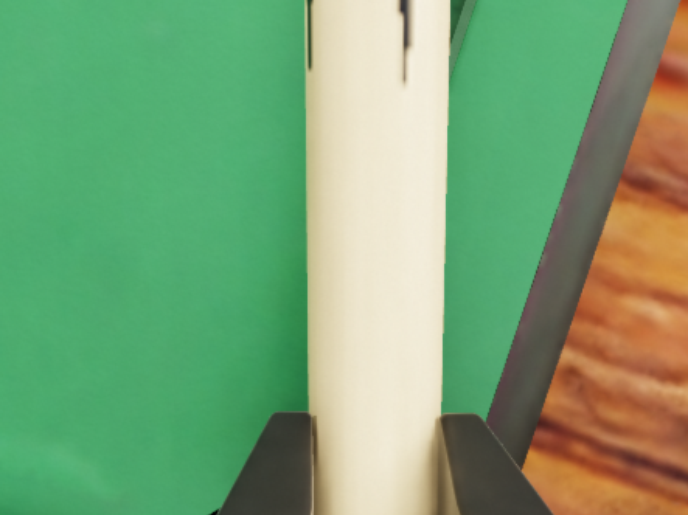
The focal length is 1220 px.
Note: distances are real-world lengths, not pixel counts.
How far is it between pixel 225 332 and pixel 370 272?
0.071 meters

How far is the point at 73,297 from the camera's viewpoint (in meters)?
0.182

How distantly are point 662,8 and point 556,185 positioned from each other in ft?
0.098

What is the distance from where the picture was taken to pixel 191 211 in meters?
0.184

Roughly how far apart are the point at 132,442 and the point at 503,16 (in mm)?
85

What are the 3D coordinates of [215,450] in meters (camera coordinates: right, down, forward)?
(-0.020, 0.030, 0.189)

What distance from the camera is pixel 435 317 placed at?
123 millimetres

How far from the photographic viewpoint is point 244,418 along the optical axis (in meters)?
0.189

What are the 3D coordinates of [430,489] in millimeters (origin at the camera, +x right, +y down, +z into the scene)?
(9, 23, 126)

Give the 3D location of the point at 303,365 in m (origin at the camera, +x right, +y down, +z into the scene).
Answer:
(-0.006, 0.017, 0.189)

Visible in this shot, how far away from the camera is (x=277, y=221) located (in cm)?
18.6

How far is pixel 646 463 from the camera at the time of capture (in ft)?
0.859

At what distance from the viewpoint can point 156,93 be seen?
181 millimetres

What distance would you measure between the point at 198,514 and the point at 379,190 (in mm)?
89

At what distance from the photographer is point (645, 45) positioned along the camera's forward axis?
177mm

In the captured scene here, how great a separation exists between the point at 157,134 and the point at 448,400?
0.058 meters

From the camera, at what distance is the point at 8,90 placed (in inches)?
6.97
